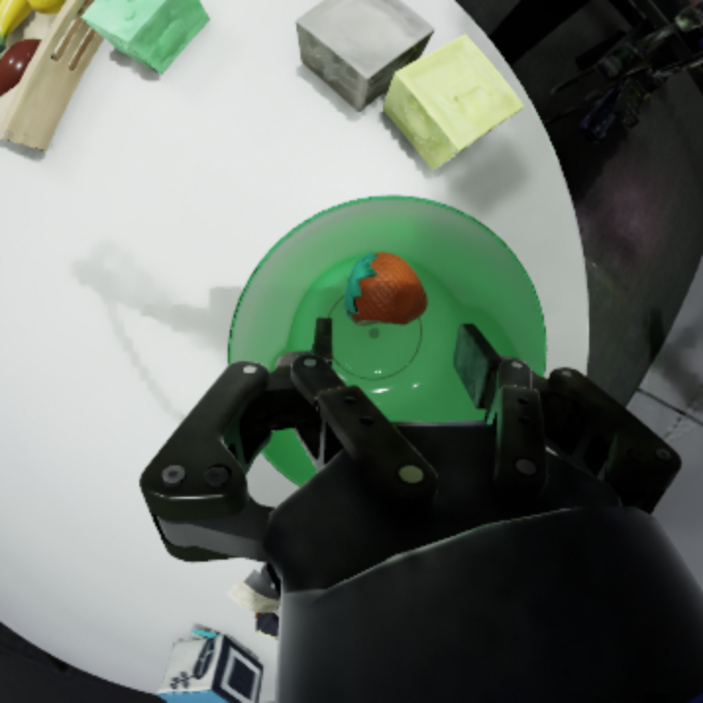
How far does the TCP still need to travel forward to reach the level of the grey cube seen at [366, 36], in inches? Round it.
2 inches
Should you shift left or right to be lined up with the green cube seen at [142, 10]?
left
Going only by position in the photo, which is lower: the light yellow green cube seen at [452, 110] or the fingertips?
the fingertips
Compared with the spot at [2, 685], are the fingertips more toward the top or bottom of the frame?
top
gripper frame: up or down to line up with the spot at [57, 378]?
down
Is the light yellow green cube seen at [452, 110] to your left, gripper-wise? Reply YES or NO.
NO
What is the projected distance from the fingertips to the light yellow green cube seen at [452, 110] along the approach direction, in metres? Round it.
0.05 metres
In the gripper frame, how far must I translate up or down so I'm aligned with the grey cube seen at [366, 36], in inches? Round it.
up: 6 inches
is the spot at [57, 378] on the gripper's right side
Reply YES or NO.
NO
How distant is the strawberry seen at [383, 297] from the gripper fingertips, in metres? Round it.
0.03 metres
